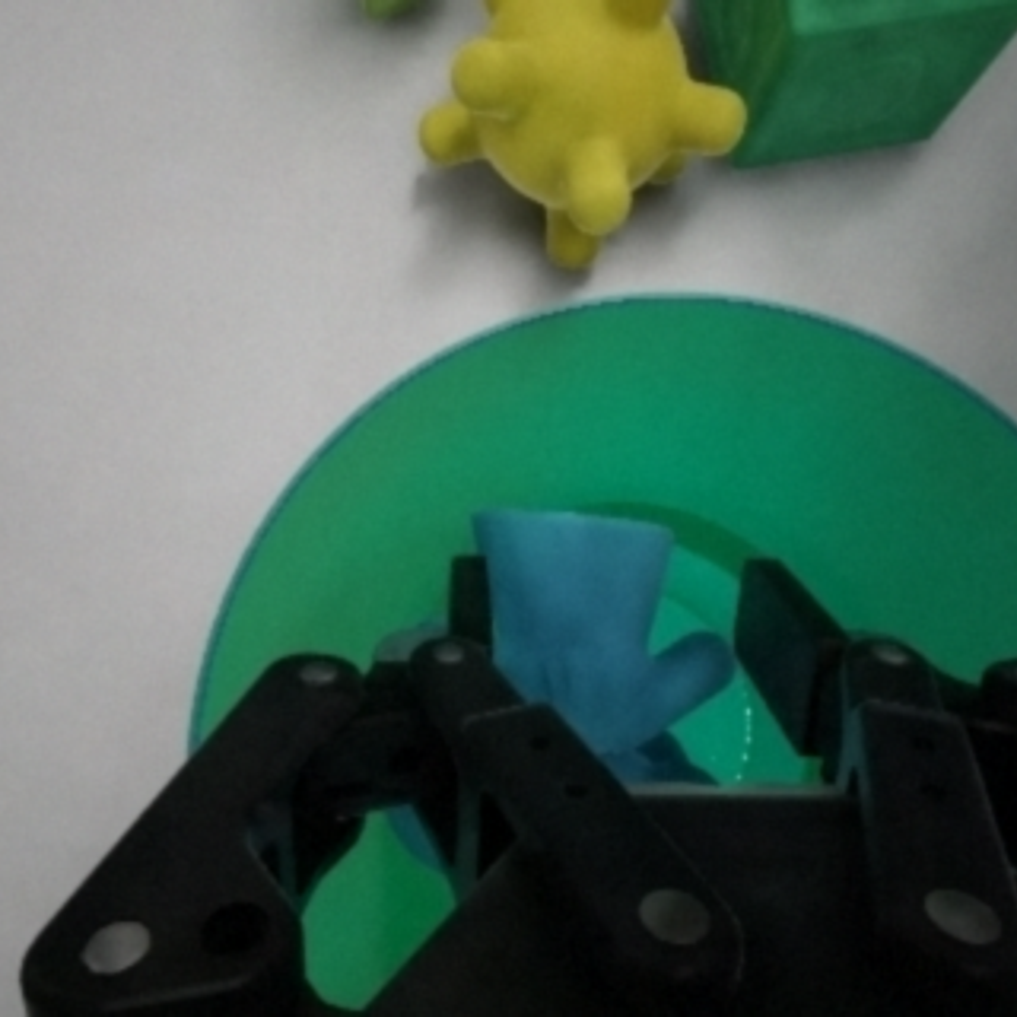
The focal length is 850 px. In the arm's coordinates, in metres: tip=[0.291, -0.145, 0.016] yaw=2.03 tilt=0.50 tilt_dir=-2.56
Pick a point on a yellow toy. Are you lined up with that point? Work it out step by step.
Yellow toy: pixel (532, 87)
Where the gripper would land: (598, 596)
Offset right in the picture ≈ -0.016 m
Offset up in the picture ≈ 0.104 m
Picture right, in the arm's axes = (cos(yaw), sin(yaw)) = (cos(2.03), sin(2.03)) = (-0.443, 0.896)
Picture up, in the arm's axes = (-sin(yaw), cos(yaw)) = (-0.896, -0.443)
Move = offset right * picture right + offset up * picture up = -0.016 * (-0.443, 0.896) + 0.104 * (-0.896, -0.443) = (-0.086, -0.060) m
New position = tip + move = (0.291, -0.145) + (-0.086, -0.060) = (0.205, -0.205) m
Distance to move = sqrt((-0.086)^2 + (-0.060)^2) = 0.105 m
Lined up (within 0.02 m)? 0.105 >= 0.02, so no
